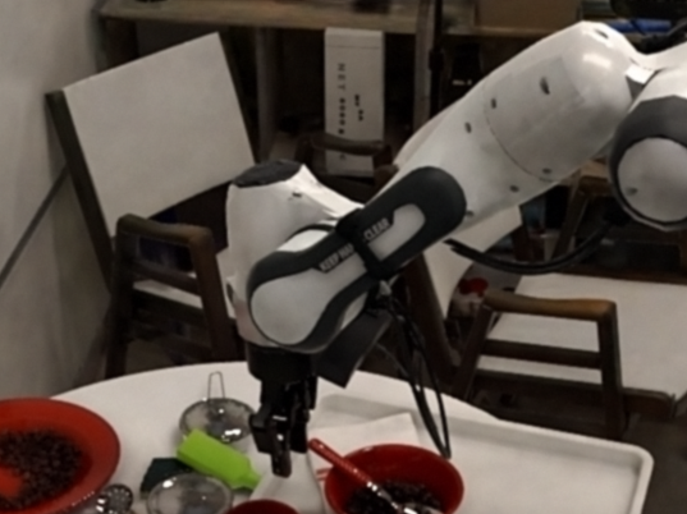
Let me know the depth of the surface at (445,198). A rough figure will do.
1.2 metres
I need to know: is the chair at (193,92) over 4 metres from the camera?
No
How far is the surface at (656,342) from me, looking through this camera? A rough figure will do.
2.6 metres
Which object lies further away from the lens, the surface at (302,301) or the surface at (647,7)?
The surface at (647,7)
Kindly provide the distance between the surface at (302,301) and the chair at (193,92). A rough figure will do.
1.8 metres
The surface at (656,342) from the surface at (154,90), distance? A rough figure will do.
1.1 metres
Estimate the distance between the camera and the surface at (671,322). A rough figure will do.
2.7 metres
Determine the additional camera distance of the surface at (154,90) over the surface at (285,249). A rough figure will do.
1.6 metres
